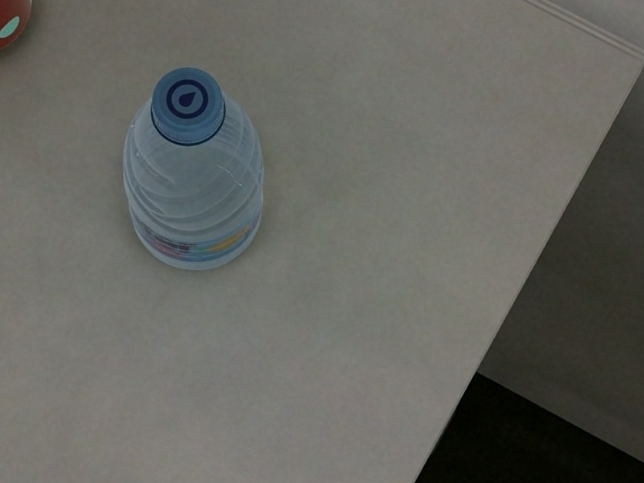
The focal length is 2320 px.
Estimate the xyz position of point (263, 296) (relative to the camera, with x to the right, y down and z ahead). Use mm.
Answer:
(-29, 27, 1144)

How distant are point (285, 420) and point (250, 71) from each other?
182 millimetres

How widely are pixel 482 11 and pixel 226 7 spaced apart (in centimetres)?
13.1

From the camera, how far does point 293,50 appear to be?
1182 mm

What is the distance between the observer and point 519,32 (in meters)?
1.188

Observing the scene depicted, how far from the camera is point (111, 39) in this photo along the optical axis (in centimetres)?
118.1

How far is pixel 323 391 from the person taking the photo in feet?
3.709

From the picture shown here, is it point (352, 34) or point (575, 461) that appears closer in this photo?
point (352, 34)

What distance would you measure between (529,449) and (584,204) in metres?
0.490

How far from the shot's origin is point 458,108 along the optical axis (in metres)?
1.175

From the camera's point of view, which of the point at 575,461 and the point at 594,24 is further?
the point at 575,461

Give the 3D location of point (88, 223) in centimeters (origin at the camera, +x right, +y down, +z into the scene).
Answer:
(-11.6, -0.9, 115.2)

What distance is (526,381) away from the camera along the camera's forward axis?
6.045 ft

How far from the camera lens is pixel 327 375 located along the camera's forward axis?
1133 mm

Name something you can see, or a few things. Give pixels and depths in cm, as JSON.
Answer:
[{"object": "clear blue water bottle", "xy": [220, 203], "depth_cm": 105.6}]

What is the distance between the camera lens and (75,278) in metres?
1.144

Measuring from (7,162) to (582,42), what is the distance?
29.9cm
